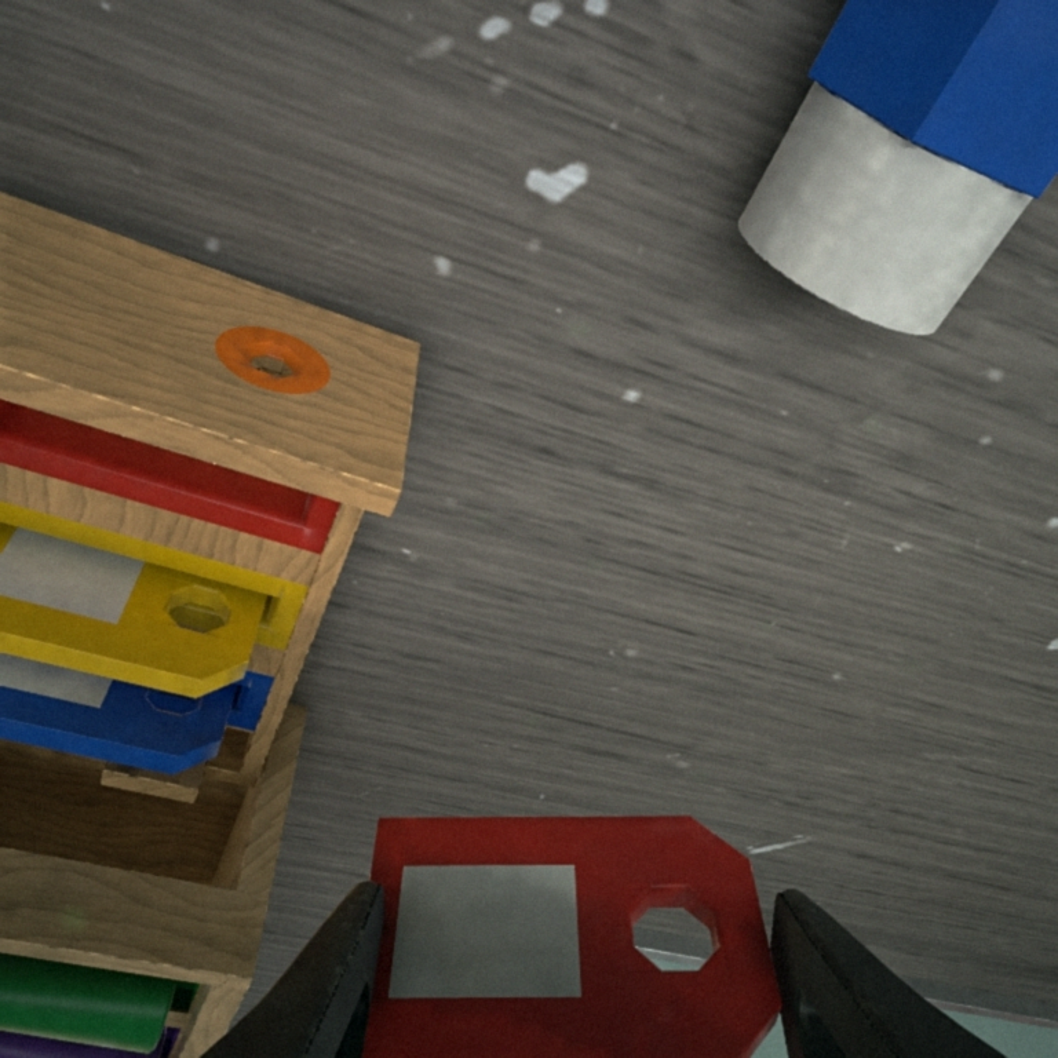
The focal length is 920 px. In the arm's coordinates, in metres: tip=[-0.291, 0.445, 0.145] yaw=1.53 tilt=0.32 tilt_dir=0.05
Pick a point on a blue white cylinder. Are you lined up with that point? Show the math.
Blue white cylinder: at (827, 179)
Where the gripper would land: (536, 474)
Offset right in the image: about 0.043 m
Offset up in the image: about 0.079 m
Image right, in the arm's axes = (cos(yaw), sin(yaw)) = (cos(1.53), sin(1.53)) = (0.041, 0.999)
Image up, in the arm's axes = (-sin(yaw), cos(yaw)) = (-0.999, 0.041)
Move = offset right * image right + offset up * image up = 0.043 * (0.041, 0.999) + 0.079 * (-0.999, 0.041) = (-0.077, 0.046) m
New position = tip + move = (-0.291, 0.445) + (-0.077, 0.046) = (-0.368, 0.491) m
Length of the move = sqrt((-0.077)^2 + 0.046^2) = 0.090 m
Lined up (within 0.02 m)? 0.090 >= 0.02, so no
